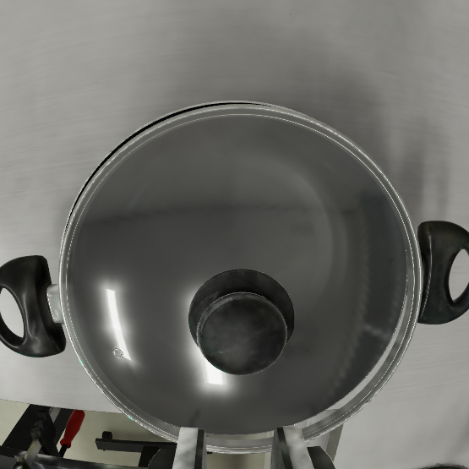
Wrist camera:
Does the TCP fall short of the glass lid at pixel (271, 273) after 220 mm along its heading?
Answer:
no
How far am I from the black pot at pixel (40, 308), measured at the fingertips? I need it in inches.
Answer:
7.4
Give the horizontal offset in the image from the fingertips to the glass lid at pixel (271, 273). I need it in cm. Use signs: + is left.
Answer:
-2.1
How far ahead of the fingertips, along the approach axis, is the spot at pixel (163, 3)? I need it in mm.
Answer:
210
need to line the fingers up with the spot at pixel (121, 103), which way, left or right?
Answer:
left
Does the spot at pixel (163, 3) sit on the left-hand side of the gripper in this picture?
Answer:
yes
